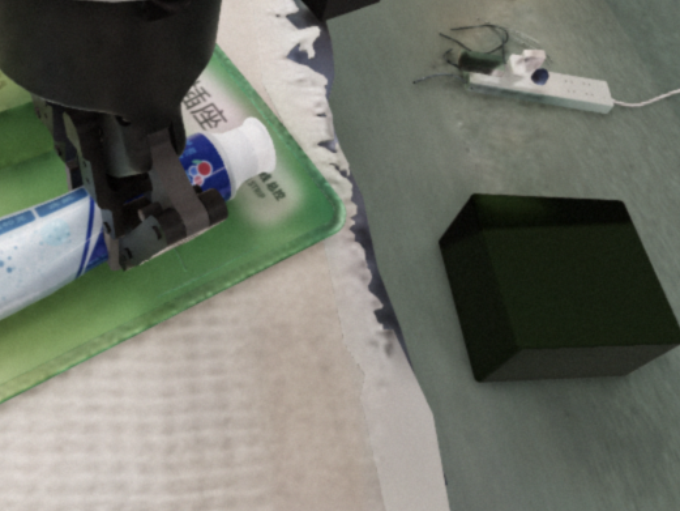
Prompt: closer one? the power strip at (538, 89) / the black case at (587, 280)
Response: the black case

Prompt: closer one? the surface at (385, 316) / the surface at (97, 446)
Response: the surface at (97, 446)

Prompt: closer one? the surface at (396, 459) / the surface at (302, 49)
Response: the surface at (396, 459)

